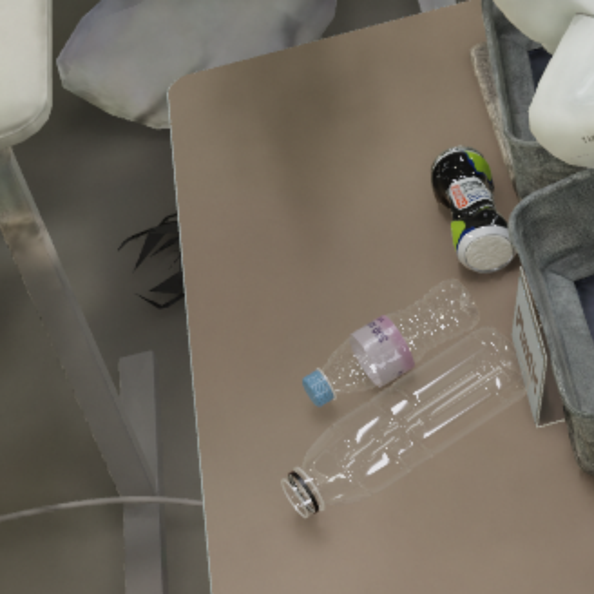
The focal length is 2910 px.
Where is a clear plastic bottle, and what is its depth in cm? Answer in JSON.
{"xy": [373, 348], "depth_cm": 256.1}
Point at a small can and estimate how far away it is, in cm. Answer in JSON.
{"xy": [451, 189], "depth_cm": 268.9}
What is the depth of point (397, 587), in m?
2.418
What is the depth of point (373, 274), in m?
2.705
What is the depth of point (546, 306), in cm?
255.2
